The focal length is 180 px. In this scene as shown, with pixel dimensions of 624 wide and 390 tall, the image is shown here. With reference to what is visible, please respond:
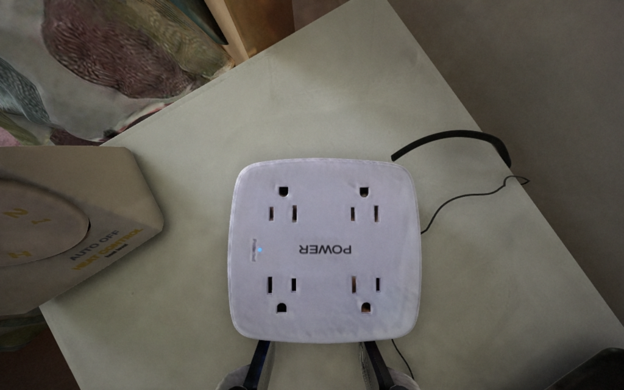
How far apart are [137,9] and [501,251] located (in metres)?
0.397

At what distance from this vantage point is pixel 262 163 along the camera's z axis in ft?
0.336

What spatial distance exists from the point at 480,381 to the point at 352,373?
0.305 ft

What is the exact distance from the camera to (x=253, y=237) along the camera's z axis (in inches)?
3.85

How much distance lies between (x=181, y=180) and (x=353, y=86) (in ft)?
0.515

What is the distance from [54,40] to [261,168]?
276 millimetres

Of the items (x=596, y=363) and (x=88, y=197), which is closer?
(x=88, y=197)

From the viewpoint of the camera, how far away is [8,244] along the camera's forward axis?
3.37 inches

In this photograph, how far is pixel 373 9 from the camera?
15.4 centimetres

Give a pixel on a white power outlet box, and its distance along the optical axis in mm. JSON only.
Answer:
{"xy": [331, 280], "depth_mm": 96}

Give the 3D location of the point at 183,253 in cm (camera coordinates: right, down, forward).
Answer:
(-9.7, 4.4, 13.6)

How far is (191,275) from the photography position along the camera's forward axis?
5.32 inches

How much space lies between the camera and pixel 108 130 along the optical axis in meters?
0.249

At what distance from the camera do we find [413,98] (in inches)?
5.83

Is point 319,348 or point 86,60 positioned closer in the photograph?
point 319,348

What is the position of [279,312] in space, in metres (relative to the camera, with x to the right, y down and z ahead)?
(-0.017, 0.063, 0.096)

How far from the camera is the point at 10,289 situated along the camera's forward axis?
0.103 m
